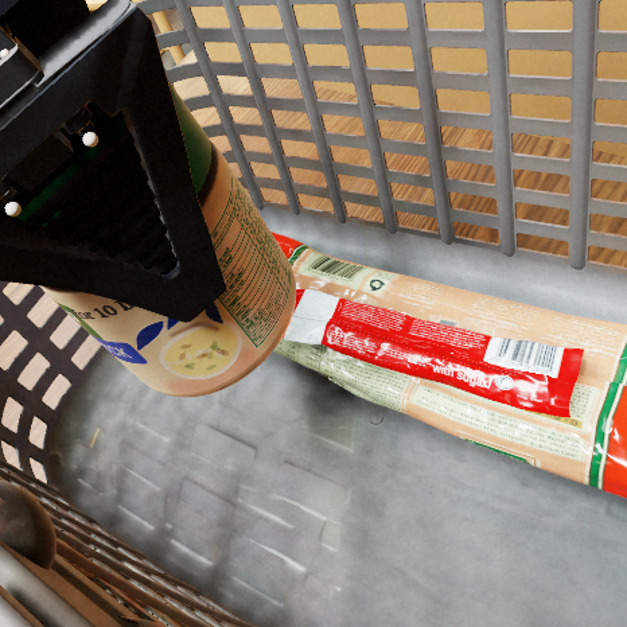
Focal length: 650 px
Input: Tell me the distance between the camera and the surface at (23, 214). (in cm) Digits only.
Output: 15.8
Input: What's the range from the camera to the red stick packet @ (404, 337)? (in cm) Digits only.
Output: 33.6
Input: Based on this photo, what's the distance between the red stick packet @ (404, 337) and the surface at (121, 327)? (in cm) Digits only.
Output: 18.4
Input: Estimate the camera's range to the surface at (285, 620). (in cm) Digits only.
Output: 31.6
